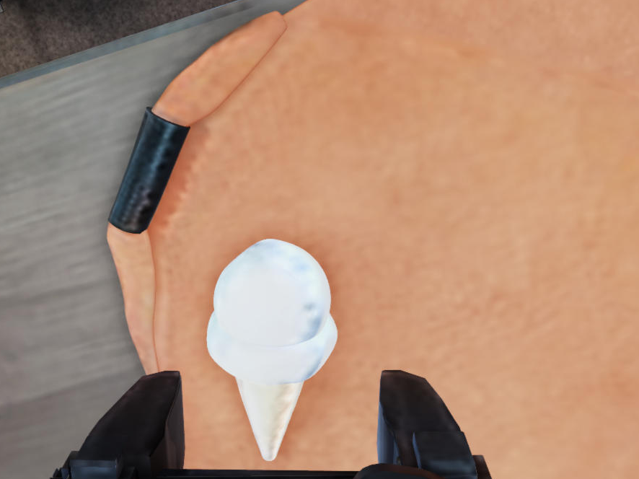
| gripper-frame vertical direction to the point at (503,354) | down |
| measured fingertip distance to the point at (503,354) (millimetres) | 103 |
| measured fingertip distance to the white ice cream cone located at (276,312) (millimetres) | 29 |
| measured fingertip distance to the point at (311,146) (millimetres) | 88 |
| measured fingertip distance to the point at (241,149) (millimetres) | 88 |
